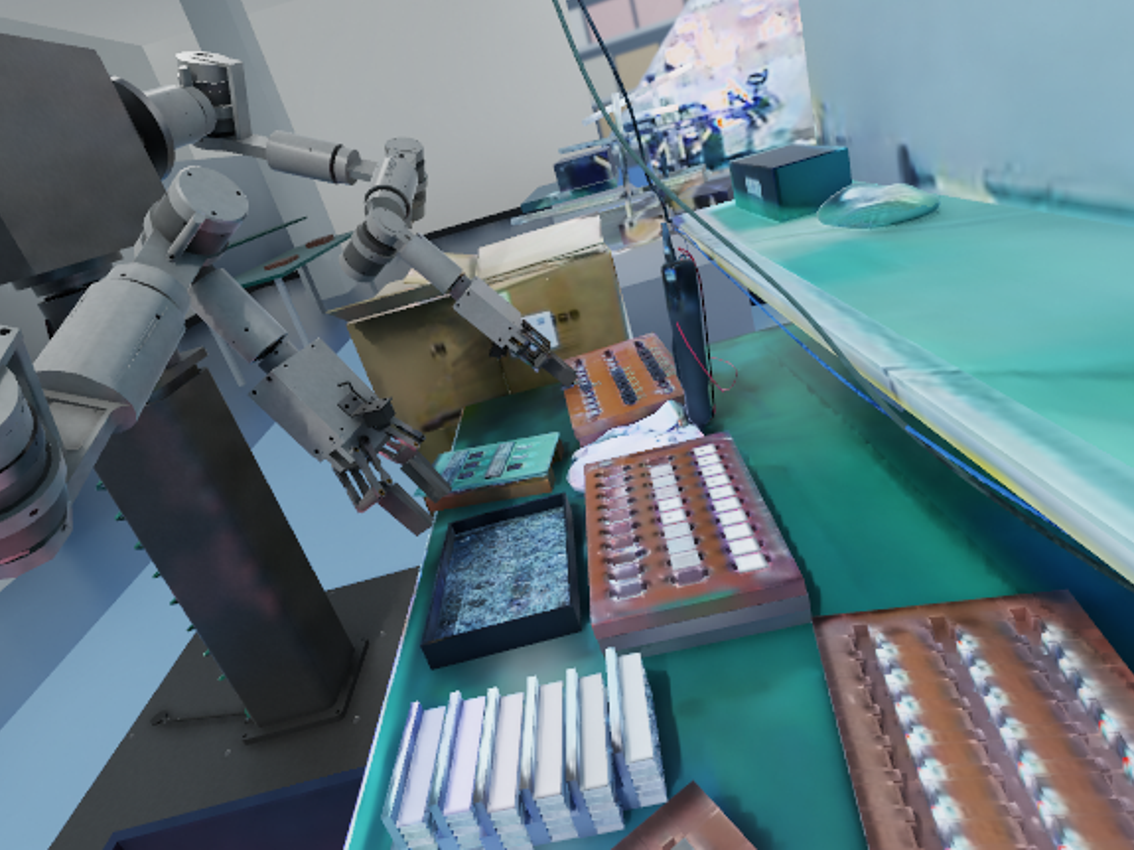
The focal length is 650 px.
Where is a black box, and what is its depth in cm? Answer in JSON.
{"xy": [770, 178], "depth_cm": 84.6}
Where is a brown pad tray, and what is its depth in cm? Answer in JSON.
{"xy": [622, 545], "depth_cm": 67.2}
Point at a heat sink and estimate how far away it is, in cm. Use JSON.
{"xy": [637, 778], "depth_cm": 45.8}
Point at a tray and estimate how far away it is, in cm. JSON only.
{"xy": [795, 620], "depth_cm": 56.9}
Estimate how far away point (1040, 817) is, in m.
0.37
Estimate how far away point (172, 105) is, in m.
1.05
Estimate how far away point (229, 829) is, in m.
0.80
